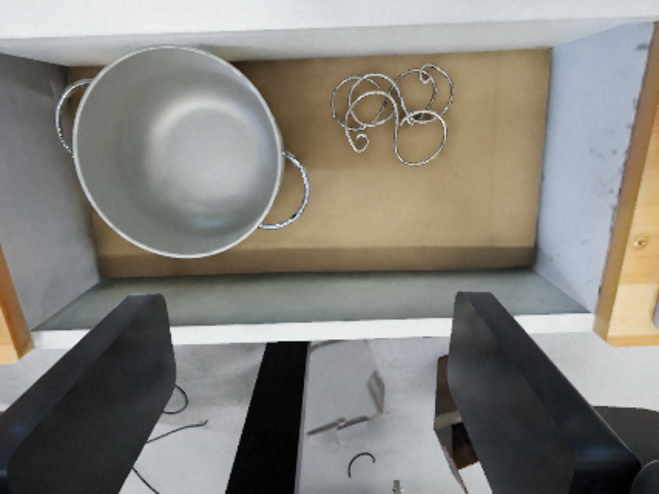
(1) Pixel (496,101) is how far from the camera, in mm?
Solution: 259 mm
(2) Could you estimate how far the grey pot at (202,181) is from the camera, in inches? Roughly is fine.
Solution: 11 in
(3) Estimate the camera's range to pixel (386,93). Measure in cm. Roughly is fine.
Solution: 25 cm
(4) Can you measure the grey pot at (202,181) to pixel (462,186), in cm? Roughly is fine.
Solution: 19 cm
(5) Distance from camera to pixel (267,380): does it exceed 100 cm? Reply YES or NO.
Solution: NO
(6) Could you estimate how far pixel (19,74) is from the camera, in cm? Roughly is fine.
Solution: 22 cm
